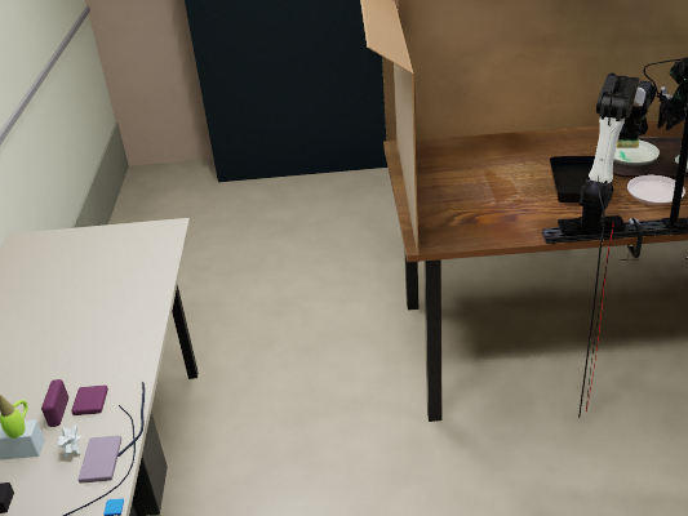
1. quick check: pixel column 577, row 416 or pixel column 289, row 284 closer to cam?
pixel column 577, row 416
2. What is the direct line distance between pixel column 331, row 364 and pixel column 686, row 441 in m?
1.33 m
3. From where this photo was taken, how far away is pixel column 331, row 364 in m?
3.23 m
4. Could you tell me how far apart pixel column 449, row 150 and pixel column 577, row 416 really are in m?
1.09 m
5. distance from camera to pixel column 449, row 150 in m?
3.08 m
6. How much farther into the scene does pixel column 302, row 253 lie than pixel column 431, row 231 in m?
1.29 m
